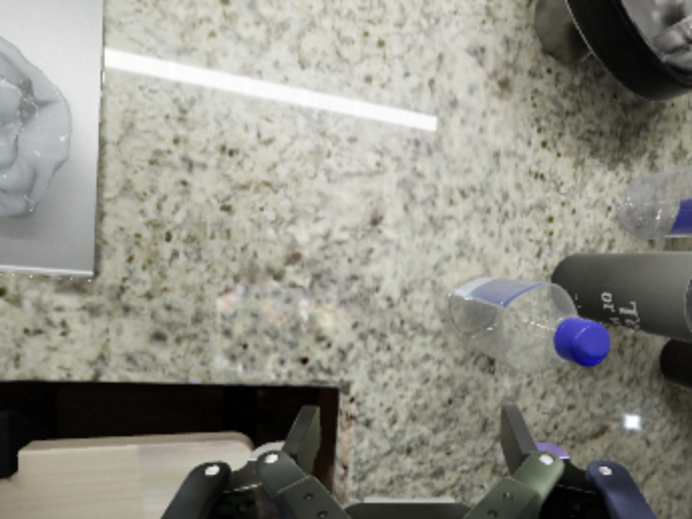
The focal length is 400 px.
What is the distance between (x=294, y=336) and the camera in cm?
37.9

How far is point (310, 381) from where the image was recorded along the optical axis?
0.380 m

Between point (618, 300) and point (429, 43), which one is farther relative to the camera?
point (429, 43)

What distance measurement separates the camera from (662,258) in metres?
0.278

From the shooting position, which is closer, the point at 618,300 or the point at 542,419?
the point at 618,300

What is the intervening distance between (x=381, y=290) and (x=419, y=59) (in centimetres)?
22.3

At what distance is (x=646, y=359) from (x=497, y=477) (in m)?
0.235

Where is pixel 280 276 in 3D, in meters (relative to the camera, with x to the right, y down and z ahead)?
(-0.051, 0.020, 0.378)

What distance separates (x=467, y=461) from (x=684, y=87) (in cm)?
40.8

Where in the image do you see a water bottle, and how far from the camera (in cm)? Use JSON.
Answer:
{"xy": [475, 320], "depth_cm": 31.1}

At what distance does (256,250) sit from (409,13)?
0.860 feet

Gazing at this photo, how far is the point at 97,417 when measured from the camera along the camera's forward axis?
3.872ft

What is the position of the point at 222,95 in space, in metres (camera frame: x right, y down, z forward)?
(-0.094, -0.132, 0.375)

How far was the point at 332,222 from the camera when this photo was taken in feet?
1.256

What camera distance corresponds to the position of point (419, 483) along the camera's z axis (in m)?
0.390

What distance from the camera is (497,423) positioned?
0.399 m

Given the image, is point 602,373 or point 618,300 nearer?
point 618,300

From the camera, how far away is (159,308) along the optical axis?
0.369m
